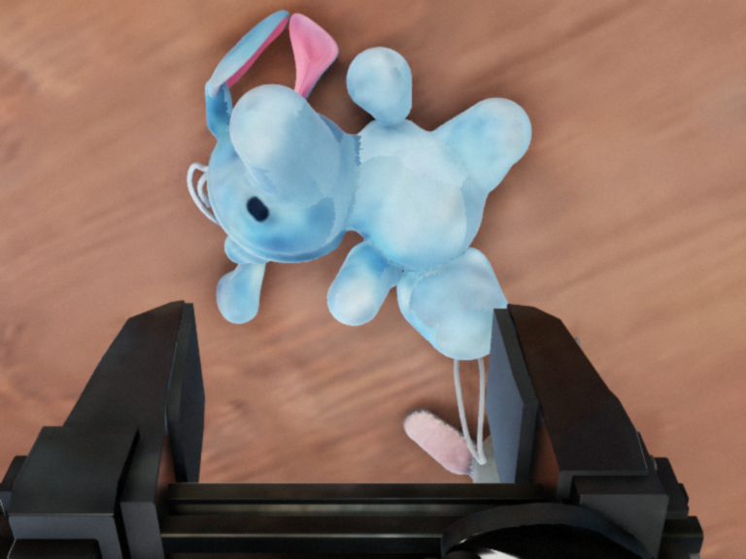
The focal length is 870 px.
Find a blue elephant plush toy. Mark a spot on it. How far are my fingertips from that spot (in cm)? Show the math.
Where the fingertips would meet: at (347, 349), depth ≈ 16.1 cm
Blue elephant plush toy: at (451, 295), depth ≈ 19.6 cm
Ahead = object depth − fingertip depth = 19.6 − 16.1 = 3.5 cm
Right of the fingertips ≈ 2.2 cm
Down from the fingertips ≈ -0.9 cm
Straight-line distance = √(ahead² + right² + down²) = √(3.5² + 2.2² + (-0.9)²) = 4.2 cm
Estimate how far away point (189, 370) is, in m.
0.144
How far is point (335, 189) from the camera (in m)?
0.186
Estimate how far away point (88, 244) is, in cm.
23.0
